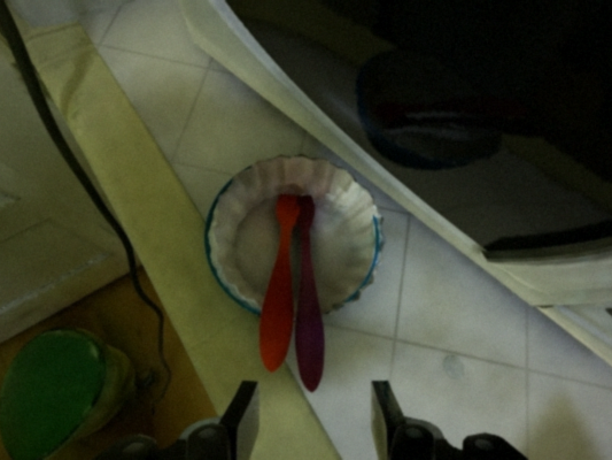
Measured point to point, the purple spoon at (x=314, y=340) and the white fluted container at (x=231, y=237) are 0.10 m apart.
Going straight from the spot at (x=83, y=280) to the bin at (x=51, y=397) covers 0.32 m.
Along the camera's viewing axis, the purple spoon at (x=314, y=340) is 0.21 m out.
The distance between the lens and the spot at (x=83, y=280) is 1.07 m.
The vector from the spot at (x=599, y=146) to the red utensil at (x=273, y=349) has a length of 0.19 m.
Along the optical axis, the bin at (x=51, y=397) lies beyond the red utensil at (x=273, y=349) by 0.66 m.
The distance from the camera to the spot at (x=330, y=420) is 0.25 m.
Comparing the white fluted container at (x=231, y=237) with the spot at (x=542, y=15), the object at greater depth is the white fluted container at (x=231, y=237).
